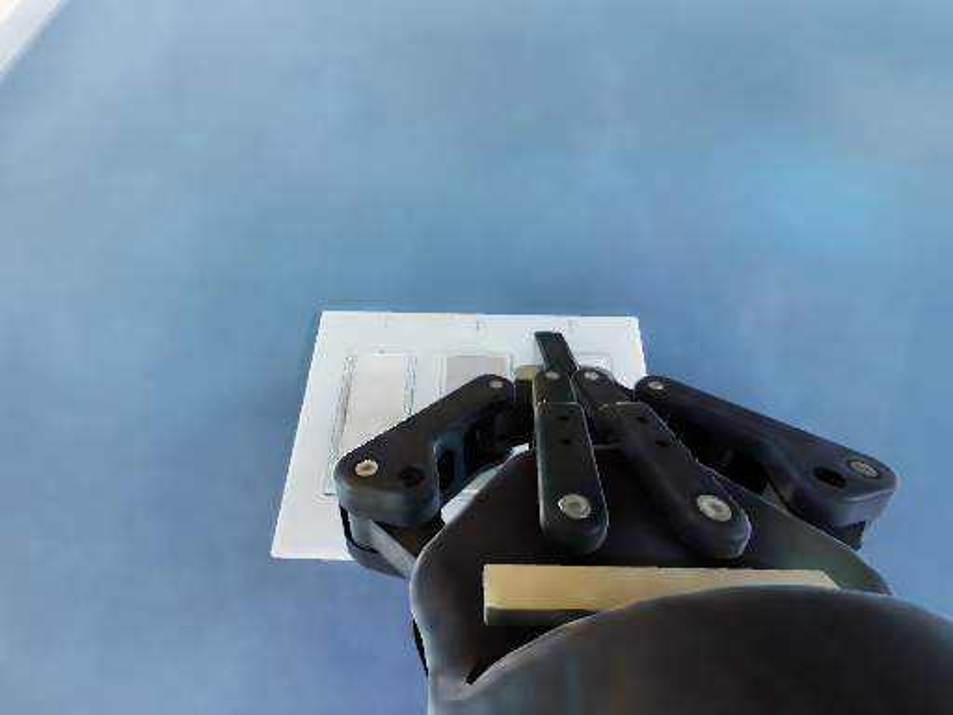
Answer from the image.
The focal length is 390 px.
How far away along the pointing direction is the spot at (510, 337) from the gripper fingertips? about 22 mm
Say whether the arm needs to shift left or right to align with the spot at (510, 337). left
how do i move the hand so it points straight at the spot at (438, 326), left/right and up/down 49 mm to the left, 2 mm up
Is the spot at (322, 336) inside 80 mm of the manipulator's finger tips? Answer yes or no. no
